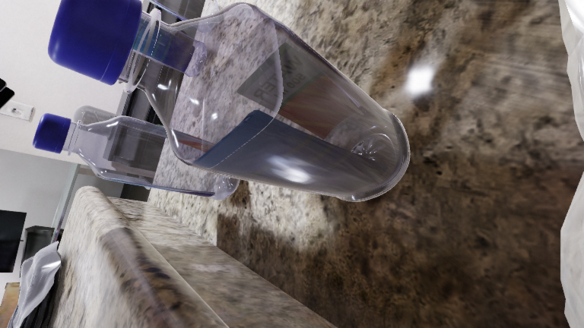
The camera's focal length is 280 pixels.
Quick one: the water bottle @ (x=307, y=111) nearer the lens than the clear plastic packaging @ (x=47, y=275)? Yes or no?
yes
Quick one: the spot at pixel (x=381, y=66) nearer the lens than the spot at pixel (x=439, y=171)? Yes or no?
no
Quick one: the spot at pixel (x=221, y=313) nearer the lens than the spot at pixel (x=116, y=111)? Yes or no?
yes
